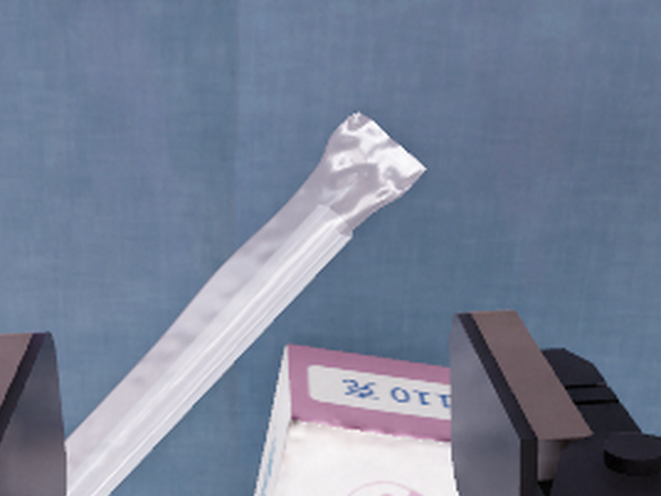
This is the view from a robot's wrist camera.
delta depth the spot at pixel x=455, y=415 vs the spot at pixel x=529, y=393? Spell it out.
Three centimetres
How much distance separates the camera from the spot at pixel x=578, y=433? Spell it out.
Twelve centimetres
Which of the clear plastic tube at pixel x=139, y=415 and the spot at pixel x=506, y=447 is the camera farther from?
The clear plastic tube at pixel x=139, y=415
